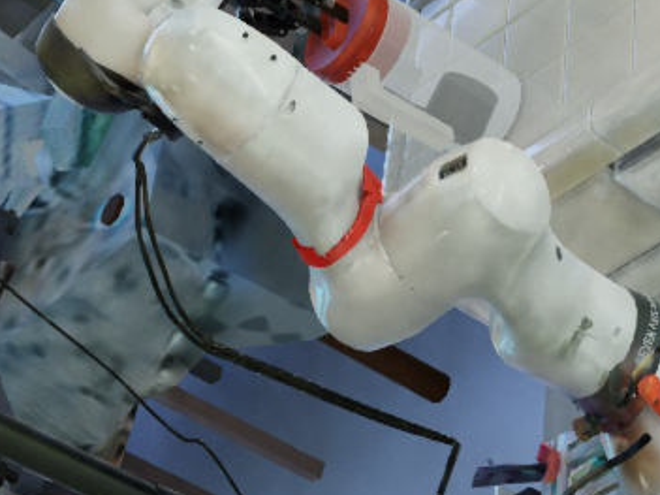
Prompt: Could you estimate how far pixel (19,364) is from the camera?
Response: 408 cm.

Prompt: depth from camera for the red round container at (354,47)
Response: 245 cm.

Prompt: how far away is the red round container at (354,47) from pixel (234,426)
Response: 200 cm.

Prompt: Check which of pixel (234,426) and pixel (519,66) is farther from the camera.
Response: Pixel (234,426).

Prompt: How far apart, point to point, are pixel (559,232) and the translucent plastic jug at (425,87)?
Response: 24 cm.

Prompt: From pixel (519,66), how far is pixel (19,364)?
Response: 173 cm.

